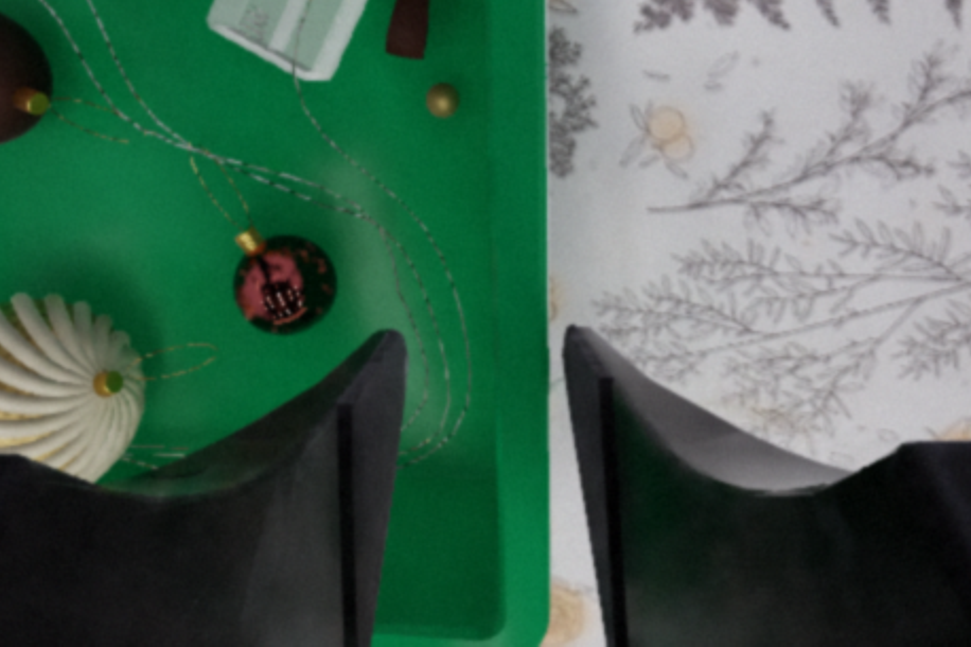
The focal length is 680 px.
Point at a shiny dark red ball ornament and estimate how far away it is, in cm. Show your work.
Location: (287, 293)
Edges: (233, 276), (336, 282)
Span in pixels = sqrt((336 - 233)**2 + (282 - 276)**2) = 103 px
Physical span ~ 2.9 cm
Depth = focal length * physical span / span in pixels = 680 * 2.9 / 103 = 19.1 cm
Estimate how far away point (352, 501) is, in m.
0.102
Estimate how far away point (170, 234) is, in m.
0.218
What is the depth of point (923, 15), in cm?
18.1
